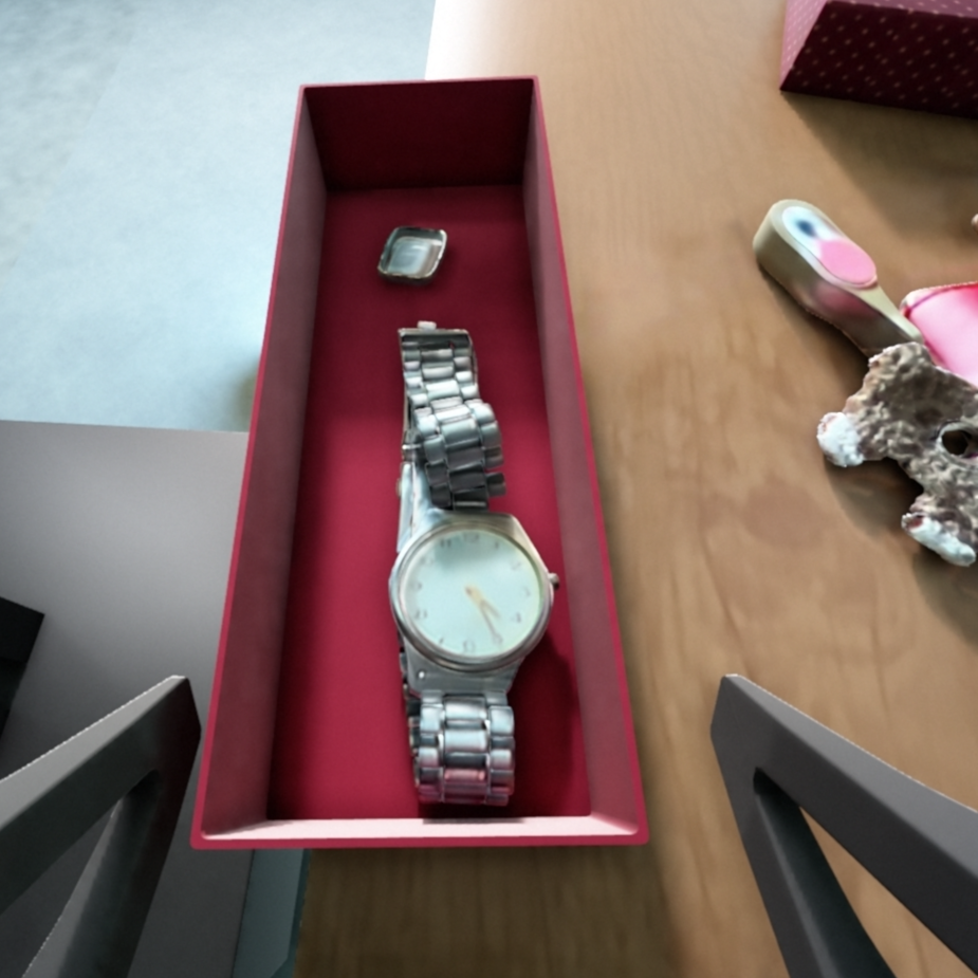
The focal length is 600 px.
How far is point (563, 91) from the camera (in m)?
0.212
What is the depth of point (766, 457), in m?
0.147
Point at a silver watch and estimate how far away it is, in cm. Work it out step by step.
Location: (466, 640)
Opposite edges: (465, 803), (481, 400)
Size in the image = sqrt((481 - 465)**2 + (803 - 400)**2) = 403 px
Physical size ~ 7.7 cm
Distance from the camera = focal length * physical size / size in the image = 600 * 7.7 / 403 = 11.5 cm
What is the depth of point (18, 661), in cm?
59.3
